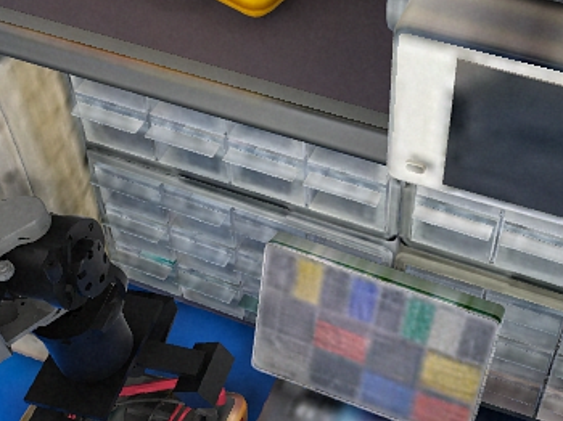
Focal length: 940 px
Length of the clear compartment box at (404, 367)?
A: 479 mm
B: 195 mm
C: 305 mm
D: 751 mm
B
depth from camera for the small black box at (301, 420)
A: 787 mm
B: 1599 mm
A
